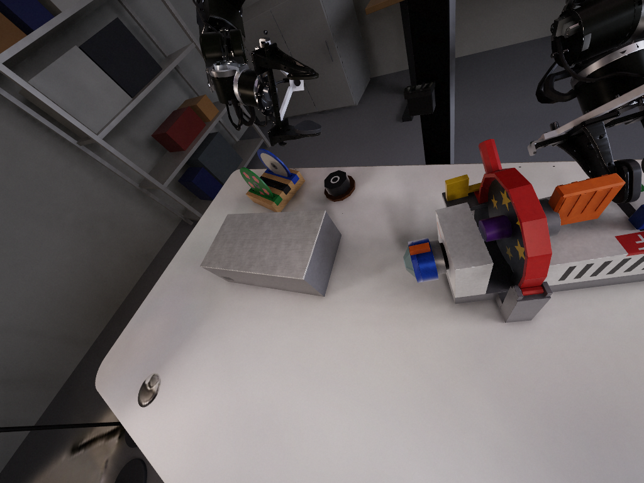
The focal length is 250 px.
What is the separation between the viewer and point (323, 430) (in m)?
0.386

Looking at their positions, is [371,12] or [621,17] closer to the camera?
[621,17]

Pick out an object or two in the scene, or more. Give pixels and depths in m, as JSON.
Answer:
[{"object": "green disc", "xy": [262, 190], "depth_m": 0.700}, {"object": "blue octagonal cylinder", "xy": [423, 266], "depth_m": 0.350}, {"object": "knob", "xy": [502, 226], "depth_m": 0.295}, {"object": "orange block handle", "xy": [592, 195], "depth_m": 0.249}, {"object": "blue fish disc", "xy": [279, 169], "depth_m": 0.711}, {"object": "large grey box", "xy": [255, 241], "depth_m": 0.538}]

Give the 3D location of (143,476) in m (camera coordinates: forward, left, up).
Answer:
(1.235, 0.894, -1.178)

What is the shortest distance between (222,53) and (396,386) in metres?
0.656

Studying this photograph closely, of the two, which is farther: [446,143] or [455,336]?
[446,143]

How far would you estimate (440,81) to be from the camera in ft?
1.535

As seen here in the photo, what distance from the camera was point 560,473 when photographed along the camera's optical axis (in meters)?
0.272

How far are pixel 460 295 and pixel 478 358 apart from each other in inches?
3.52

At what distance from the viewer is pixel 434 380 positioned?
36.1cm

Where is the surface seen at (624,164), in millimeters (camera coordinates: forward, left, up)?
(254, -312, 79)

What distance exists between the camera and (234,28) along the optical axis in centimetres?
49.2

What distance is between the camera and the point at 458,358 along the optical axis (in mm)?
362

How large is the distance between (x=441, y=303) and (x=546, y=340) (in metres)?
0.133

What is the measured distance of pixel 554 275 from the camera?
1.015ft

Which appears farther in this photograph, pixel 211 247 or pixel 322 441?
pixel 211 247

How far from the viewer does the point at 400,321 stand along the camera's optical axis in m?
0.422

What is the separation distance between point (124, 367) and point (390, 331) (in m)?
0.698
